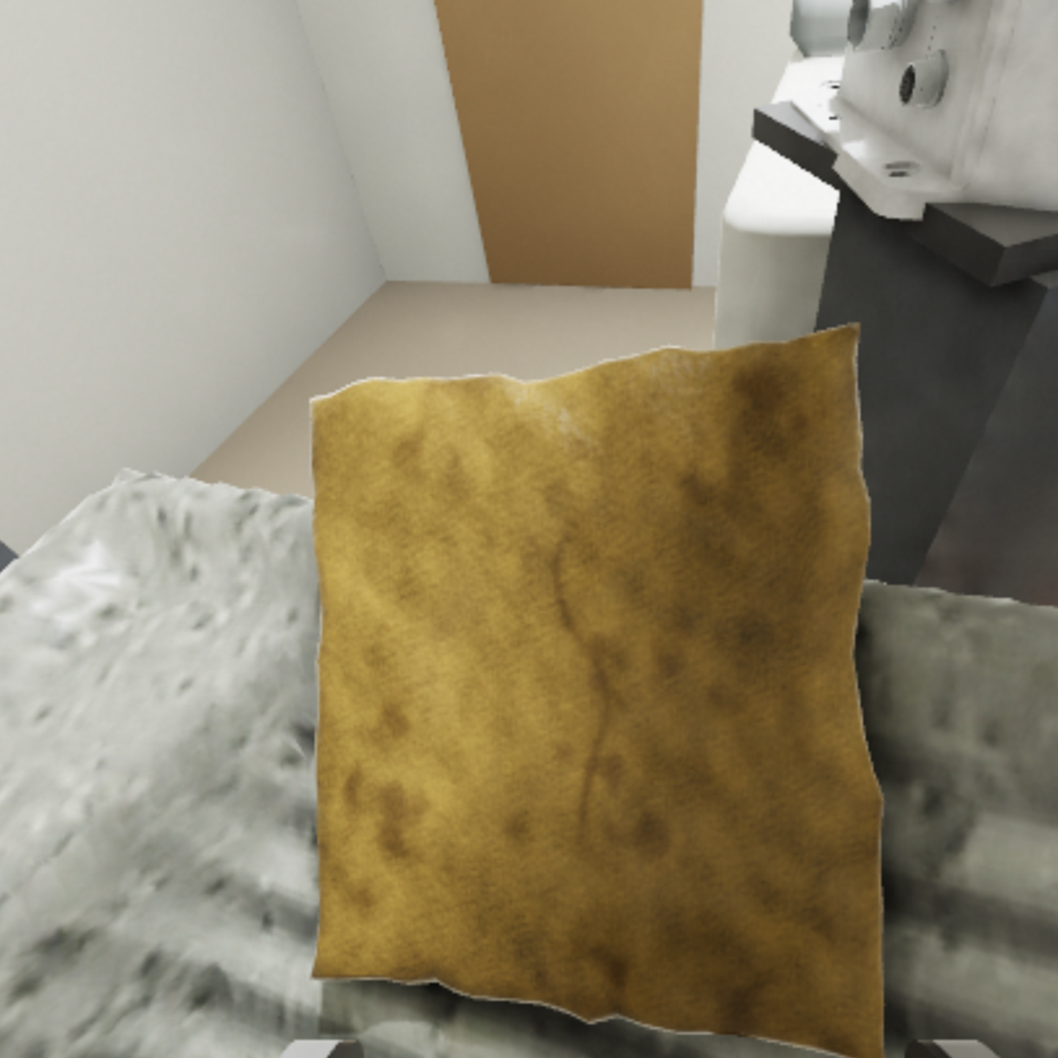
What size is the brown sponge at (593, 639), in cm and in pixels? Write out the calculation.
True span ≈ 12.8 cm
Endpoints: (591, 367), (597, 1021)
Span in the image = √((597 − 591)² + (1021 − 367)²) = 654 px
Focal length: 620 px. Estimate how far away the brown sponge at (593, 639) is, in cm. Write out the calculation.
Depth = focal length × true span / span in the image = 620 × 12.8 / 654 = 12.1 cm
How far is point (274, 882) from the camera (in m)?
0.16
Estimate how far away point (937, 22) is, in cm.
23.5
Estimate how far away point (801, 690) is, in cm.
11.0
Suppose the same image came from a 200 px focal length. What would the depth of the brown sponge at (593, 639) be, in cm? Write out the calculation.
Depth = focal length × true span / span in the image = 200 × 12.8 / 654 = 3.9 cm
